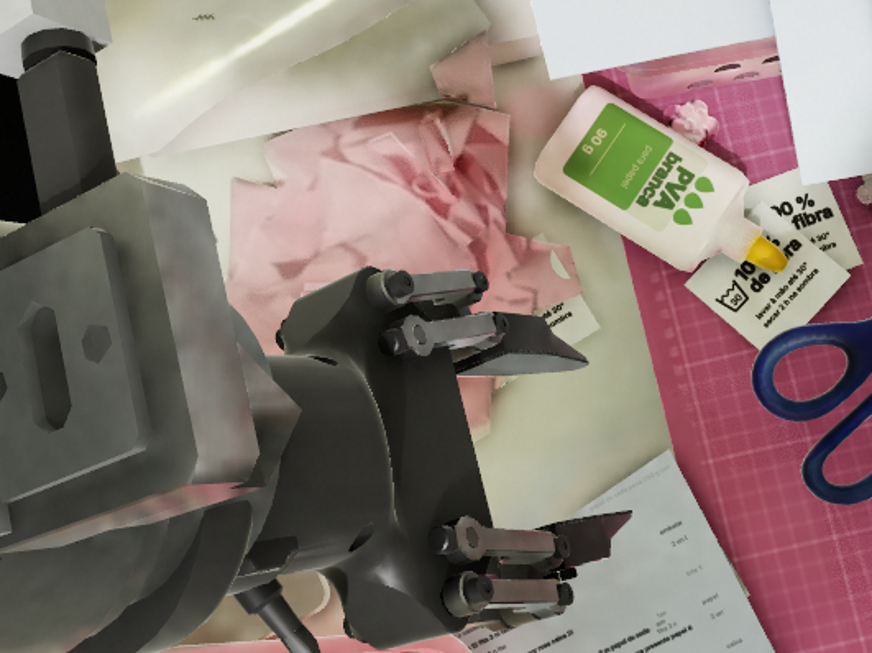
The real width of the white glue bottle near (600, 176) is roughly 6 centimetres.
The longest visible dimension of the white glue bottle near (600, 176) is 12 centimetres.
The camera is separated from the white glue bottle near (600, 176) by 58 centimetres.
